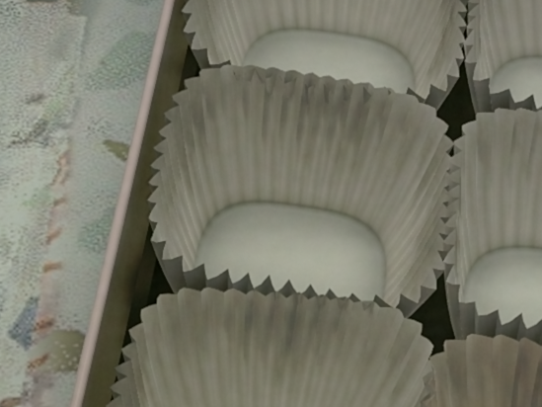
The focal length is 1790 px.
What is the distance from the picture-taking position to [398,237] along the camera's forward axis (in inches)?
15.08

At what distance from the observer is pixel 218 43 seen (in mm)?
402

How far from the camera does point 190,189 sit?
0.38 m

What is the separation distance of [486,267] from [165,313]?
0.275 ft

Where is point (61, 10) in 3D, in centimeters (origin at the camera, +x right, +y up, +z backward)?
(-5.0, 4.6, -43.2)

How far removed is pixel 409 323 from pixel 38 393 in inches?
3.18

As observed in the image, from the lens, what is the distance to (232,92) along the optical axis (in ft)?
1.23

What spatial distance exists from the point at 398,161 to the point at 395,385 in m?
0.06

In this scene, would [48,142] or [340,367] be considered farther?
[48,142]

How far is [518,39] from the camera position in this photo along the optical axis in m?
0.42

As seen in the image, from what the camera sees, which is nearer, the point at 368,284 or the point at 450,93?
the point at 368,284

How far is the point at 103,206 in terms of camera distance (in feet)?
1.30

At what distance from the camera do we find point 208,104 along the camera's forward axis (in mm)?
375

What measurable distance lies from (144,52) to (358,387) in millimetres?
113

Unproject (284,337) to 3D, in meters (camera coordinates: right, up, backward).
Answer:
(0.003, -0.026, -0.345)

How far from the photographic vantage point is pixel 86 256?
0.39 m

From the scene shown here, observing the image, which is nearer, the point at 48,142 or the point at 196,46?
the point at 196,46
